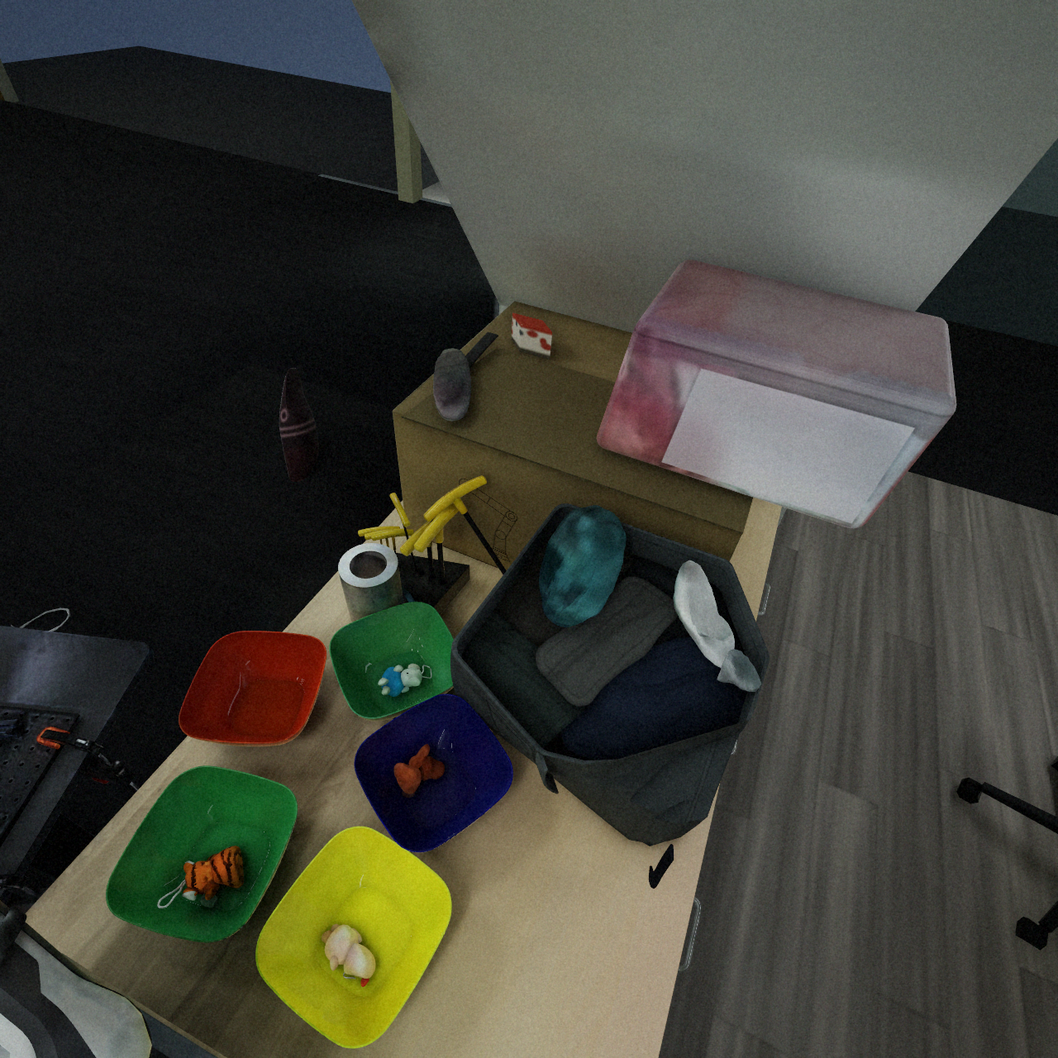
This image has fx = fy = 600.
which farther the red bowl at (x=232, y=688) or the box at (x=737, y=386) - the red bowl
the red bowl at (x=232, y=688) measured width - 192 millimetres
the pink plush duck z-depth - 745 millimetres
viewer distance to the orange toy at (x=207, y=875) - 801 millimetres
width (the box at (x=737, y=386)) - 422 millimetres
